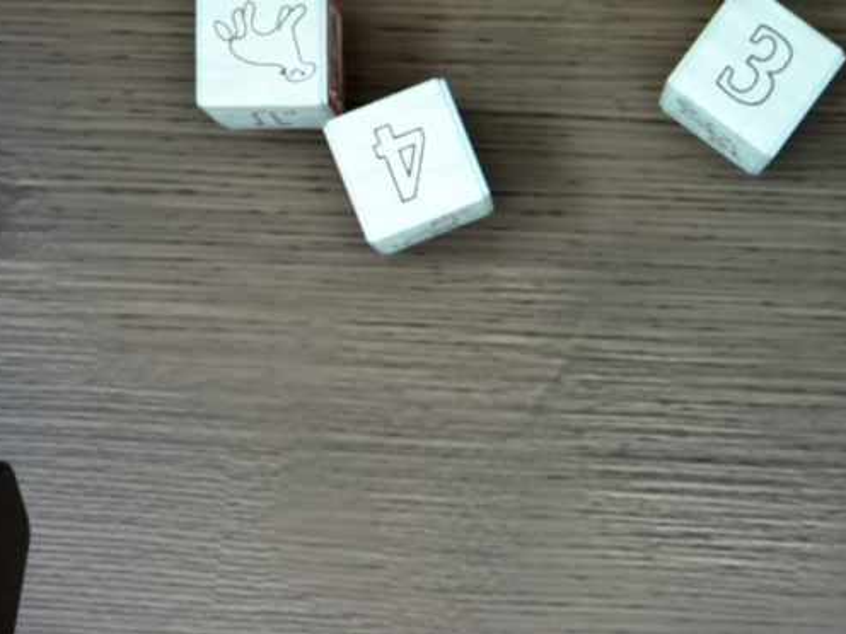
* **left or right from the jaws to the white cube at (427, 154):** left
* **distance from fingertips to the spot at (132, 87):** 26.4 centimeters
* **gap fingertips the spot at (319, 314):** 23.7 centimeters
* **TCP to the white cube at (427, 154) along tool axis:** 19.2 centimeters
